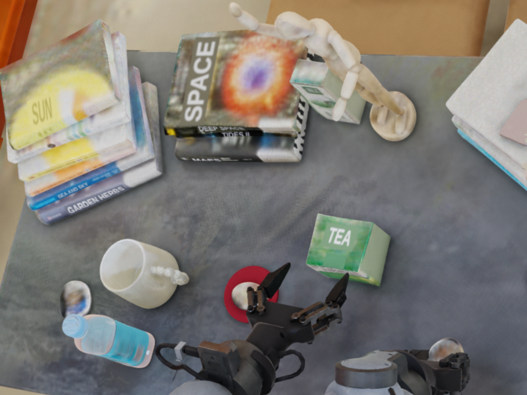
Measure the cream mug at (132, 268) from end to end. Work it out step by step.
True size ≈ 11.7 cm
Edge pixels: (104, 254), (175, 289)
Size in the image = √((175 − 104)² + (289 − 254)²) = 79 px
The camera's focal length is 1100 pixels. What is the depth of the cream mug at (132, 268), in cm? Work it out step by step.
Depth = focal length × true size ÷ size in the image = 1100 × 11.7 ÷ 79 = 162.9 cm
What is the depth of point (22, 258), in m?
1.814
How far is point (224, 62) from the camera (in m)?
1.691
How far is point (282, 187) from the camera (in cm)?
163.9
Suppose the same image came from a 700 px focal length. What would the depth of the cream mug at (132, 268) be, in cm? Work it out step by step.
Depth = focal length × true size ÷ size in the image = 700 × 11.7 ÷ 79 = 103.7 cm
